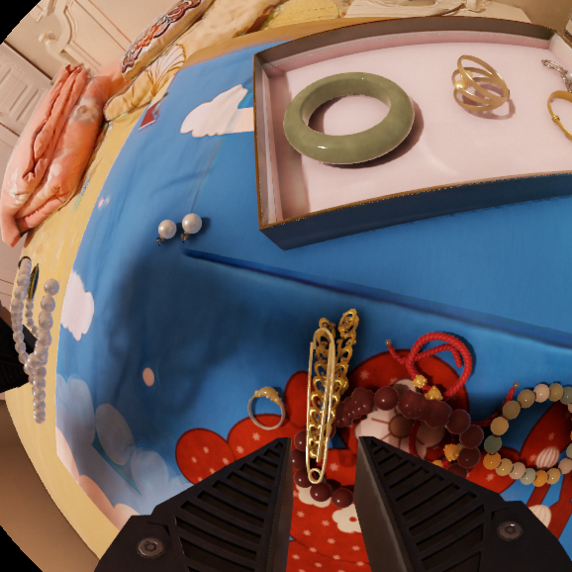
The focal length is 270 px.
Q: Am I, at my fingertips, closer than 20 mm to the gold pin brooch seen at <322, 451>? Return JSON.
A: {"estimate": false}
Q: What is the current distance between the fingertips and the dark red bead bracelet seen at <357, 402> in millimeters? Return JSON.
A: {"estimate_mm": 42}
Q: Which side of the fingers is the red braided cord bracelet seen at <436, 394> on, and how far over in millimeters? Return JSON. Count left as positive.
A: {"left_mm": -51}
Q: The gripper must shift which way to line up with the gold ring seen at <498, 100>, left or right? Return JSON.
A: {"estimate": "right"}
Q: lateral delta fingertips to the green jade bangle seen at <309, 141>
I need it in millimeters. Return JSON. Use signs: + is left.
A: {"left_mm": 5}
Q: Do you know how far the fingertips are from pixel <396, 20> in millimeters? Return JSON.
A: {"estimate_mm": 285}
